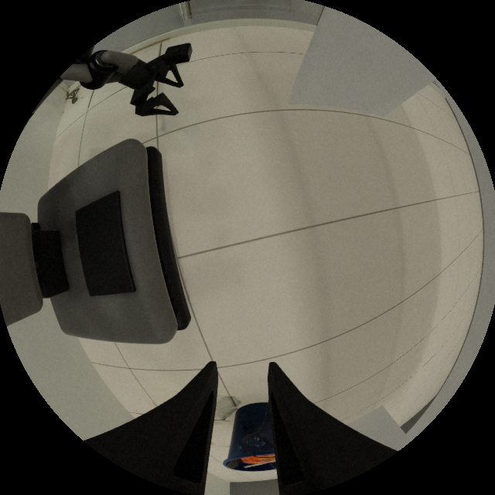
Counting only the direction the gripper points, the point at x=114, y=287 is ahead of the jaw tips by 7.6 inches.
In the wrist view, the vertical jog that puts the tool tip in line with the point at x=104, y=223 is 3.0 inches up.
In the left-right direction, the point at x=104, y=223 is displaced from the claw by 10.9 inches to the left.
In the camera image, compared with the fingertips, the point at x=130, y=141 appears higher.
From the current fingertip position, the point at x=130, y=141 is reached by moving 9.8 inches to the left, 9.9 inches up and 9.4 inches forward.
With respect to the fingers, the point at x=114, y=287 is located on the left.
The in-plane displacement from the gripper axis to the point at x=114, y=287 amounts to 10.3 inches to the left and 2.0 inches down.
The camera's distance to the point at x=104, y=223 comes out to 10.3 inches.
